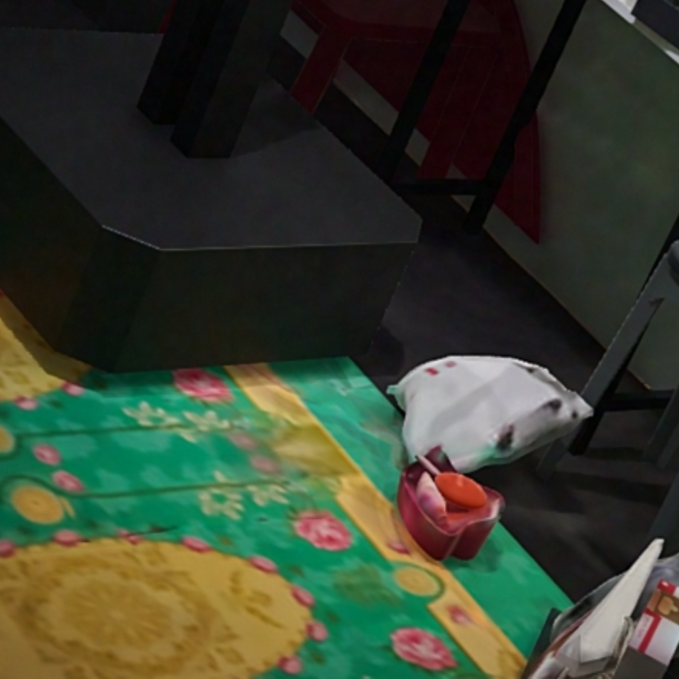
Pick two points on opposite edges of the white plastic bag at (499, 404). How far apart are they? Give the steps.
Actual span ≈ 24.6 cm
Endpoints: (402, 430), (564, 387)
Apparent span = √((564 − 402)² + (430 − 387)²) = 168 px
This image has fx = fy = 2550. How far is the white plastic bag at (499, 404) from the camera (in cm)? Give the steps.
Depth = focal length × actual span ÷ apparent span = 2550 × 24.6 ÷ 168 = 373.4 cm
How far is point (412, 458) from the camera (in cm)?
369.1
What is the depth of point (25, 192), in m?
3.582
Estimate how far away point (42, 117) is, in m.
3.671
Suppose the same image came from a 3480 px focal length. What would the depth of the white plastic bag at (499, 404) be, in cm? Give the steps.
Depth = focal length × actual span ÷ apparent span = 3480 × 24.6 ÷ 168 = 509.6 cm
